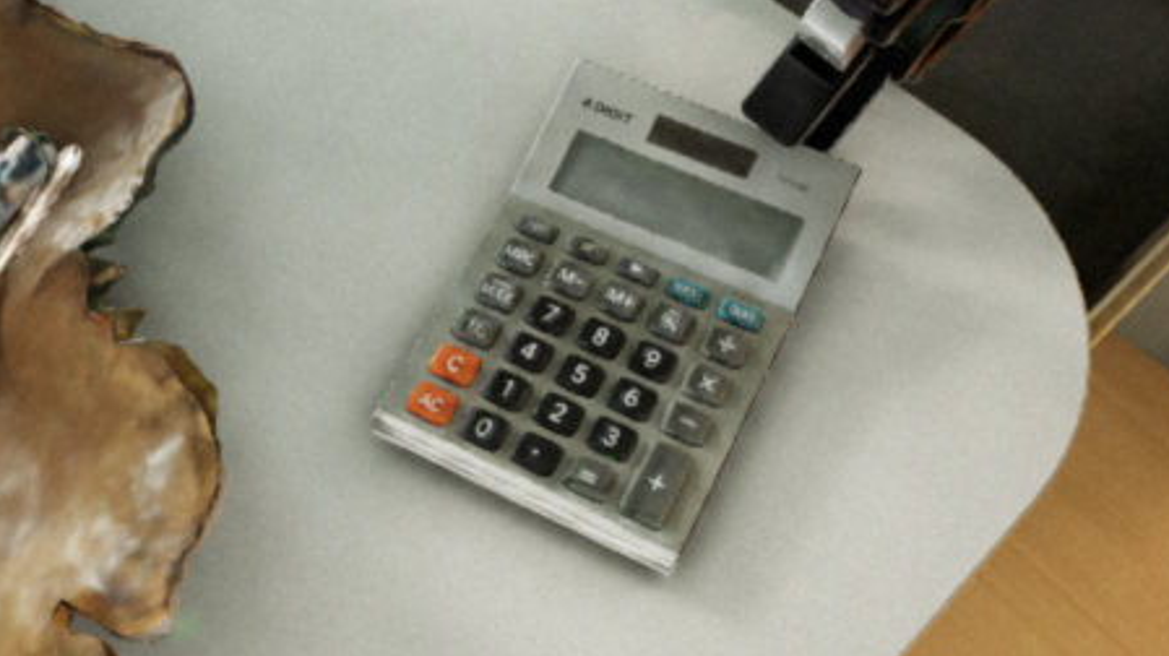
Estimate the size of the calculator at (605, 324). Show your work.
Actual span ≈ 14.4 cm
Edge pixels: (518, 504), (710, 109)
Apparent span = √((710 - 518)² + (504 - 109)²) = 439 px
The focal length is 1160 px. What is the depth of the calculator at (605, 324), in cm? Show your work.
Distance = focal length · actual span / apparent span = 1160 · 14.4 / 439 = 38.1 cm
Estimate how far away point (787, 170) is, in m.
0.373
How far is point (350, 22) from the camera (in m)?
0.443
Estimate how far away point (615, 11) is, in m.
0.442
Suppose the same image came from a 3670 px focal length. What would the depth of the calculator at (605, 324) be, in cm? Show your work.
Distance = focal length · actual span / apparent span = 3670 · 14.4 / 439 = 120.4 cm
